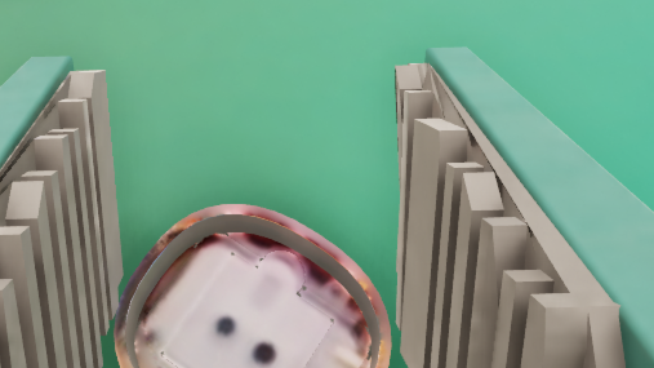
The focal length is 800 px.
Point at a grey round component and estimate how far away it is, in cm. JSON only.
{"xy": [223, 337], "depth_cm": 8.9}
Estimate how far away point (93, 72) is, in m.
0.071
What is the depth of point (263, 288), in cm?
9.2
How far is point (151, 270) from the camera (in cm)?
8.9
